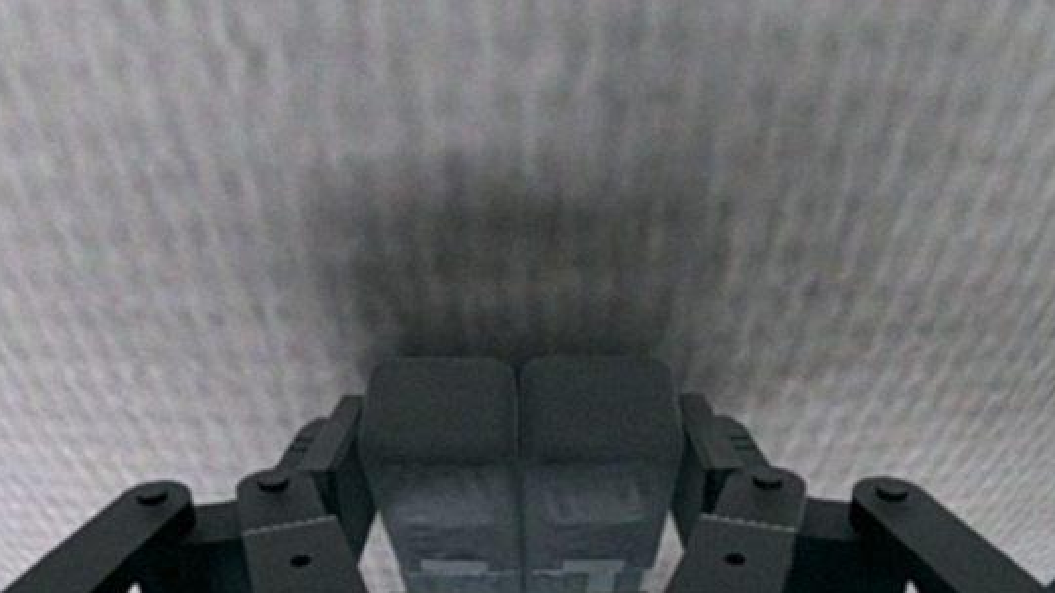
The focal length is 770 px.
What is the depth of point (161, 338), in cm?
14.8
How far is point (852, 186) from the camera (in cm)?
13.0
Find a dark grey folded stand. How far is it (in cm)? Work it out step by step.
Location: (465, 501)
Opposite edges: (367, 482), (675, 479)
Size in pixels = sqrt((675 - 367)**2 + (482 - 479)**2) = 308 px
Physical size ~ 5.6 cm
Depth = focal length * physical size / size in pixels = 770 * 5.6 / 308 = 14.0 cm
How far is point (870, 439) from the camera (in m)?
0.189
